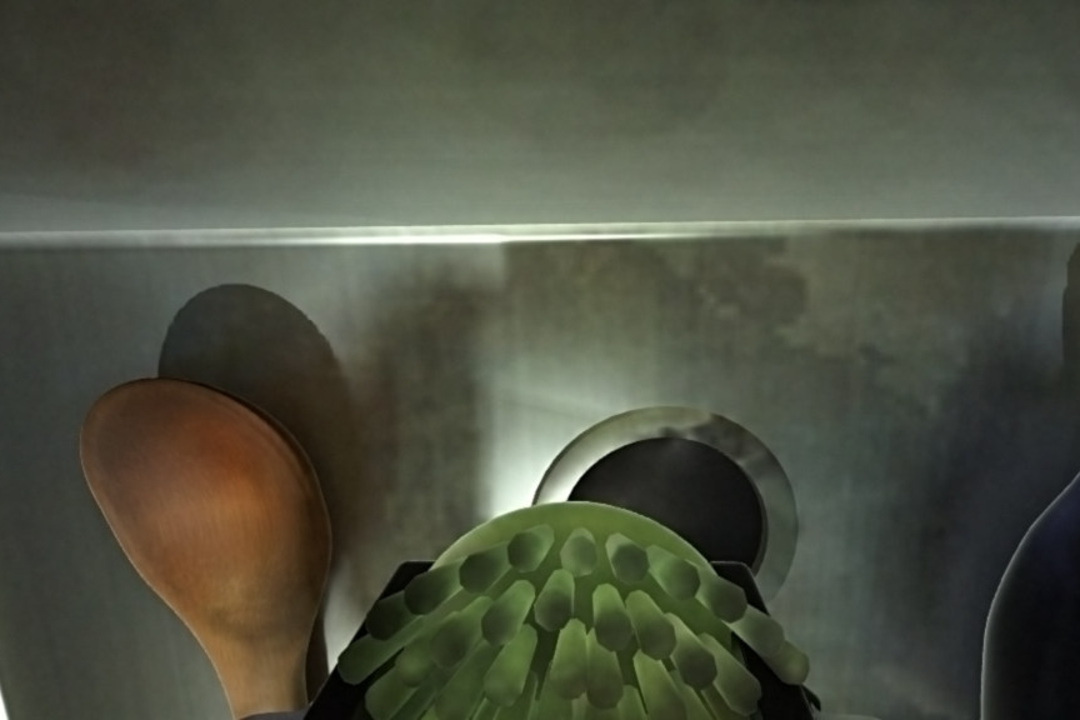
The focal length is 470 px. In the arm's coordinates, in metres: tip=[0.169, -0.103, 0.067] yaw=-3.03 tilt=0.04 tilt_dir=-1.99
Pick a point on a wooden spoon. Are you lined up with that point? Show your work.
Wooden spoon: pixel (149, 453)
Where the gripper would land: (584, 440)
Error right in the picture ≈ -0.133 m
Error up in the picture ≈ 0.006 m (measured in the arm's xy plane; from this camera angle, the point appears below the landing spot)
Picture right, in the arm's axes = (cos(yaw), sin(yaw)) = (cos(-3.03), sin(-3.03)) = (-0.994, -0.111)
Picture up, in the arm's axes = (-sin(yaw), cos(yaw)) = (0.111, -0.994)
Move = error right · picture right + error up · picture up = -0.133 · (-0.994, -0.111) + 0.006 · (0.111, -0.994) = (0.133, 0.009) m
Target = tip + move = (0.169, -0.103) + (0.133, 0.009) = (0.302, -0.094) m
Length of the move = √(0.133² + 0.009²) = 0.133 m
Lined up (within 0.02 m)? 0.133 ≥ 0.02, so no
